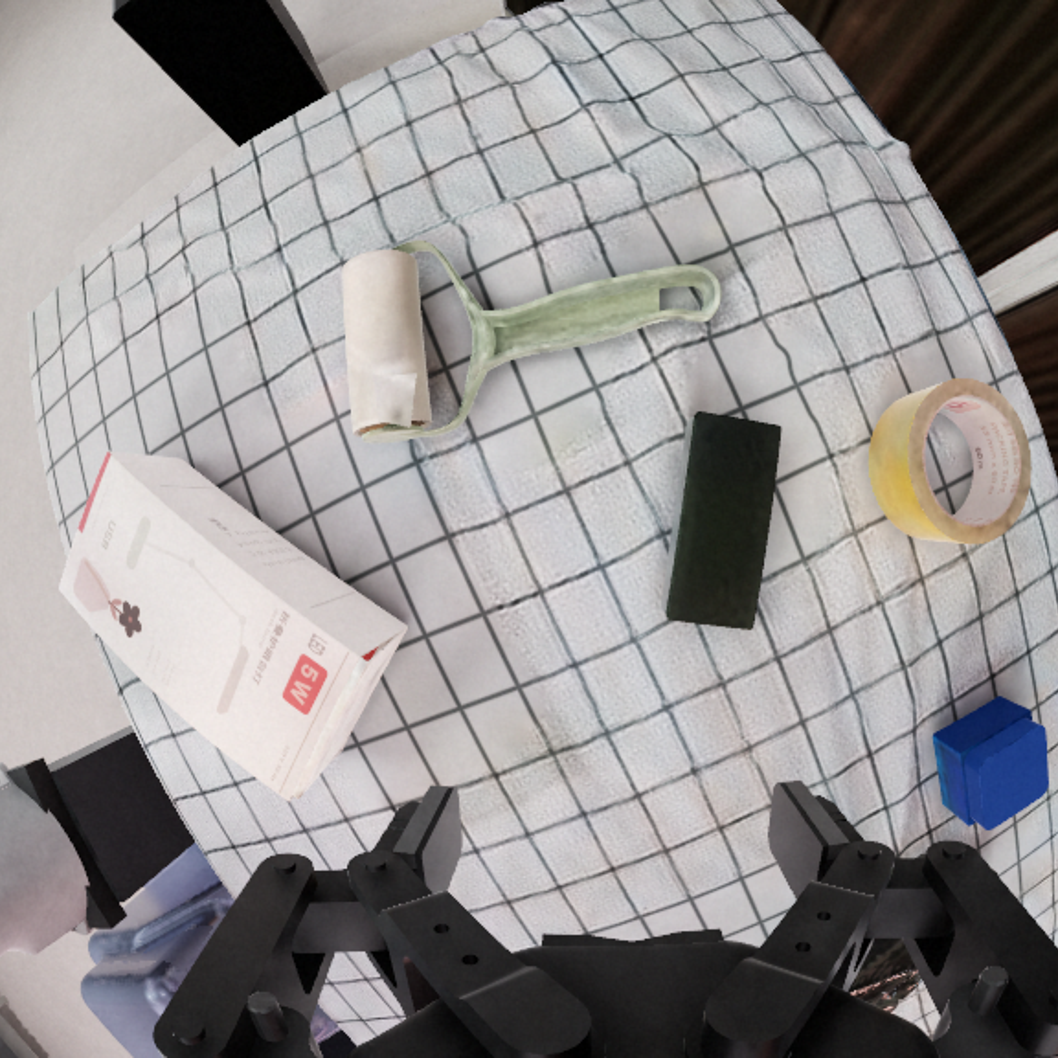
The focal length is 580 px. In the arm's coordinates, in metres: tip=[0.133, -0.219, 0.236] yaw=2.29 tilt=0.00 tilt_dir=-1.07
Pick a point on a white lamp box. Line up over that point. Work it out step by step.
White lamp box: pixel (219, 608)
Spot straight below the gripper: (603, 654)
Error right in the picture ≈ -0.196 m
Error up in the picture ≈ 0.035 m
Picture right, in the arm's axes = (cos(yaw), sin(yaw)) = (cos(2.29), sin(2.29)) = (-0.659, 0.752)
Picture up, in the arm's axes = (-sin(yaw), cos(yaw)) = (-0.752, -0.659)
Move = error right · picture right + error up · picture up = -0.196 · (-0.659, 0.752) + 0.035 · (-0.752, -0.659) = (0.103, -0.170) m
Goal = tip + move = (0.133, -0.219) + (0.103, -0.170) = (0.236, -0.389) m
Distance to move = √(0.103² + (-0.170)²) = 0.199 m
Lined up before the move (within 0.02 m)? 0.199 ≥ 0.02, so no
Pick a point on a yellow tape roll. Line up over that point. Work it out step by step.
Yellow tape roll: pixel (899, 483)
Spot straight below the gripper: (603, 654)
Error right in the picture ≈ 0.163 m
Error up in the picture ≈ 0.098 m
Picture right, in the arm's axes = (cos(yaw), sin(yaw)) = (cos(2.29), sin(2.29)) = (-0.659, 0.752)
Picture up, in the arm's axes = (-sin(yaw), cos(yaw)) = (-0.752, -0.659)
Move = error right · picture right + error up · picture up = 0.163 · (-0.659, 0.752) + 0.098 · (-0.752, -0.659) = (-0.181, 0.058) m
Goal = tip + move = (0.133, -0.219) + (-0.181, 0.058) = (-0.048, -0.161) m
Distance to move = √((-0.181)² + 0.058²) = 0.190 m
Lined up before the move (within 0.02 m)? 0.190 ≥ 0.02, so no
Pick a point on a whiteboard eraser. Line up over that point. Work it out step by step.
Whiteboard eraser: pixel (715, 579)
Spot straight below the gripper: (603, 654)
Error right in the picture ≈ 0.057 m
Error up in the picture ≈ 0.047 m
Picture right, in the arm's axes = (cos(yaw), sin(yaw)) = (cos(2.29), sin(2.29)) = (-0.659, 0.752)
Picture up, in the arm's axes = (-sin(yaw), cos(yaw)) = (-0.752, -0.659)
Move = error right · picture right + error up · picture up = 0.057 · (-0.659, 0.752) + 0.047 · (-0.752, -0.659) = (-0.073, 0.012) m
Goal = tip + move = (0.133, -0.219) + (-0.073, 0.012) = (0.060, -0.207) m
Distance to move = √((-0.073)² + 0.012²) = 0.074 m
Lined up before the move (within 0.02 m)? 0.074 ≥ 0.02, so no
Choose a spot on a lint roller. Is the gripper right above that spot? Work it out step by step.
Lint roller: pixel (386, 342)
Spot straight below the gripper: (603, 654)
Error right in the picture ≈ -0.114 m
Error up in the picture ≈ 0.172 m
Picture right, in the arm's axes = (cos(yaw), sin(yaw)) = (cos(2.29), sin(2.29)) = (-0.659, 0.752)
Picture up, in the arm's axes = (-sin(yaw), cos(yaw)) = (-0.752, -0.659)
Move = error right · picture right + error up · picture up = -0.114 · (-0.659, 0.752) + 0.172 · (-0.752, -0.659) = (-0.054, -0.199) m
Goal = tip + move = (0.133, -0.219) + (-0.054, -0.199) = (0.079, -0.418) m
Distance to move = √((-0.054)² + (-0.199)²) = 0.206 m
Lined up (within 0.02 m)? 0.206 ≥ 0.02, so no
